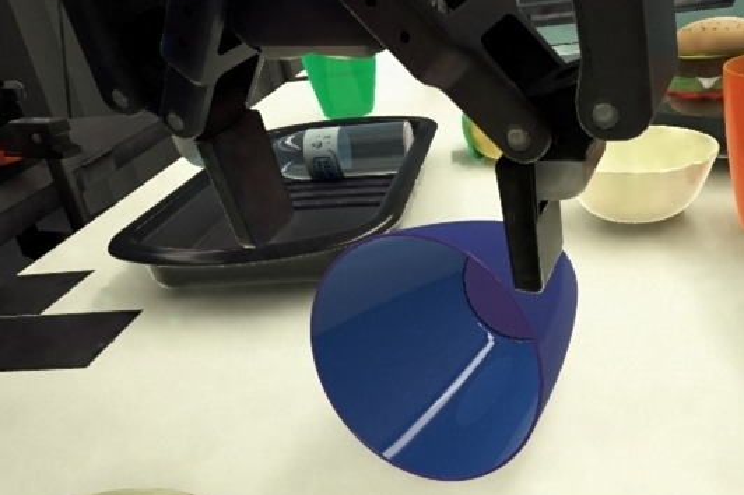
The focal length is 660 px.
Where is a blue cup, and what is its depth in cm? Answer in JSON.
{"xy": [386, 309], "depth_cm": 23.8}
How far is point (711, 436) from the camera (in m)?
0.208
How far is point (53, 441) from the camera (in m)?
0.244
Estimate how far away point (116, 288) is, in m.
0.359
